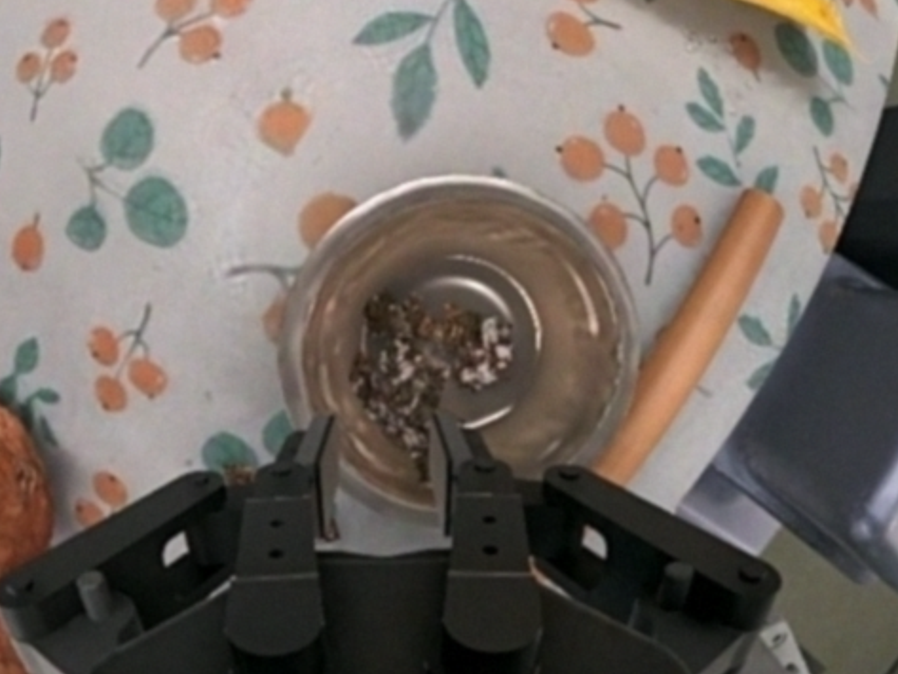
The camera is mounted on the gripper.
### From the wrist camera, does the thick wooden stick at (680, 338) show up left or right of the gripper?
Right.

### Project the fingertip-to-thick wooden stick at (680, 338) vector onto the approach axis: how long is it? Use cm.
5.3 centimeters.

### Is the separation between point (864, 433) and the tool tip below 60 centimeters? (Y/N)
Y.

